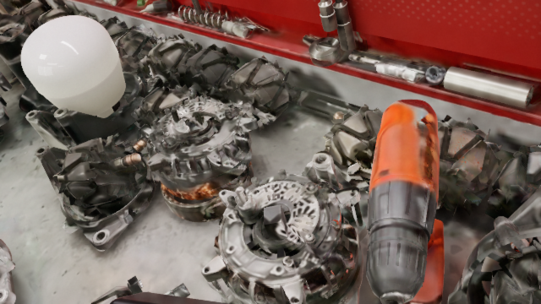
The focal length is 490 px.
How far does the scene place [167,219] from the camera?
2.124 feet

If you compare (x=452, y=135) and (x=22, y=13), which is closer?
(x=452, y=135)

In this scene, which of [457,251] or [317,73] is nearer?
[457,251]

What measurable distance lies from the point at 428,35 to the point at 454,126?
102 millimetres

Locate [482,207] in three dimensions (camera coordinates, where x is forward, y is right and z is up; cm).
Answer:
(54.1, 23.3, -6.1)

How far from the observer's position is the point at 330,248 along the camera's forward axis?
1.308 ft

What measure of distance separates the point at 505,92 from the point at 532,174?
81 mm

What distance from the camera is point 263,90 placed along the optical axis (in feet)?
2.17

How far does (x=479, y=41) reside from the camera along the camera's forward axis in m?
0.46

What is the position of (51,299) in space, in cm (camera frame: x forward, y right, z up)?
(60.5, -26.9, -18.2)

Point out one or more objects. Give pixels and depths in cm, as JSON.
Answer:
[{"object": "alternator", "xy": [198, 123], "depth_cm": 62.9}, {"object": "dark machine component", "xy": [104, 165], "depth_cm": 63.3}, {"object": "white dome lamp", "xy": [53, 53], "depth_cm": 62.2}, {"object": "orange cordless drill", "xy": [396, 230], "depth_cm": 30.3}]

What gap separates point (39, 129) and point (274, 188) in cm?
47.5

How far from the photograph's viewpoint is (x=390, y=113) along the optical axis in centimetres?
38.0

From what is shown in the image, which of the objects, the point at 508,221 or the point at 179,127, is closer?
the point at 508,221

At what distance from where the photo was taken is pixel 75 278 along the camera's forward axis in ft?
2.03

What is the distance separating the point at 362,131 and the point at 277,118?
0.21 meters

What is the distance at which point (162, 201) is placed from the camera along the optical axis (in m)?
0.67

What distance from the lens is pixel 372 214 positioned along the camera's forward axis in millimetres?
324
